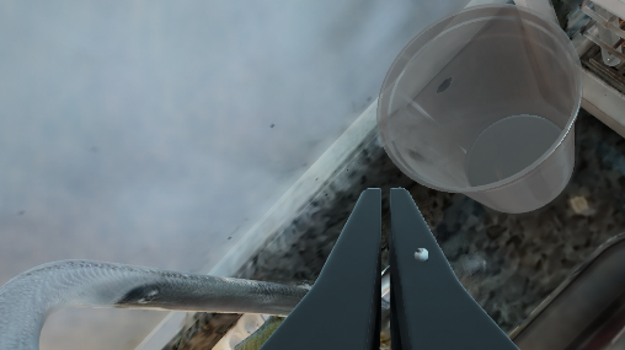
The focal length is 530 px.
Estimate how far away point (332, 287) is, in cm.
6.5
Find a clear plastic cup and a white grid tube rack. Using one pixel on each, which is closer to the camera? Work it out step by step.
Clear plastic cup: at (490, 122), depth ≈ 41.1 cm
White grid tube rack: at (608, 23), depth ≈ 30.1 cm
Compare the depths: 30.1 < 41.1
Closer: white grid tube rack
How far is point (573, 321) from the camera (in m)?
0.441
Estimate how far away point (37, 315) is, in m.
0.157
